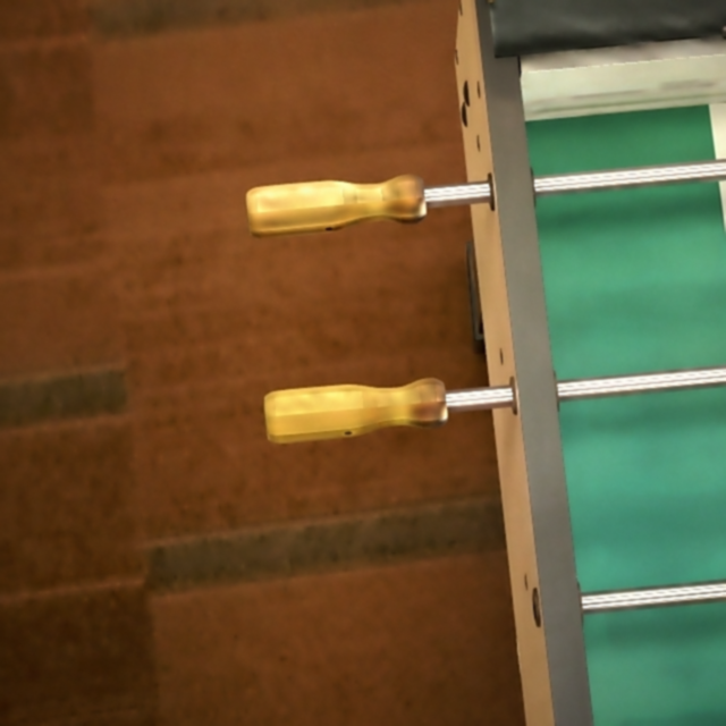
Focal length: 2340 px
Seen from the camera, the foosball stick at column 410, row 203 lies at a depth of 1.7m.
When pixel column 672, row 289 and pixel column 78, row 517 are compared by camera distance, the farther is pixel column 78, row 517.
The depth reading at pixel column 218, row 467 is 2.5m.
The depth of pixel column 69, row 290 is 2.5m.
